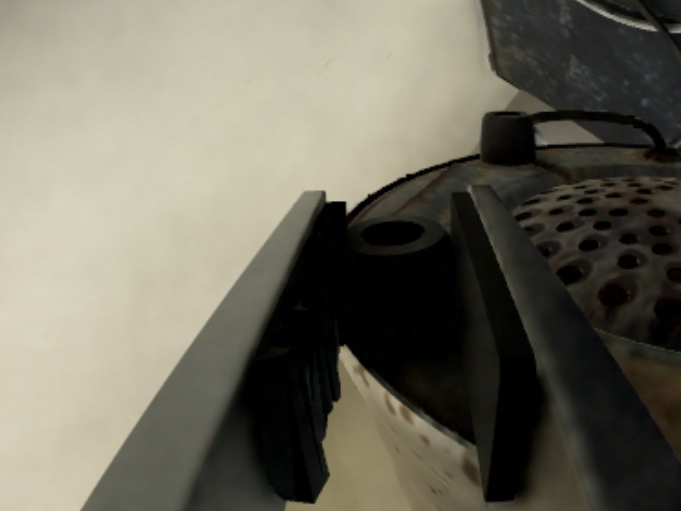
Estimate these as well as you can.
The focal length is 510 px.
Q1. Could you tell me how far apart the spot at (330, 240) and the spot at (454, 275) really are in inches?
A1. 1 inch

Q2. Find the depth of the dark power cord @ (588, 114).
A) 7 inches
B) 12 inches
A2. A

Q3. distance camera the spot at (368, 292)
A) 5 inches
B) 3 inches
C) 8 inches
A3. B

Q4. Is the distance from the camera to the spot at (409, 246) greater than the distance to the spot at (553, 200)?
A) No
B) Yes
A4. A

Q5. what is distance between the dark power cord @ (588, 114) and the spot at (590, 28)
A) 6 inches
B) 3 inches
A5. A

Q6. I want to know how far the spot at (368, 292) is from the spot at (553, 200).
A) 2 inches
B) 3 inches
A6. B

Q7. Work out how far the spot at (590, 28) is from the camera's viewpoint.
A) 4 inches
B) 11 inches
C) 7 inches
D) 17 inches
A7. B

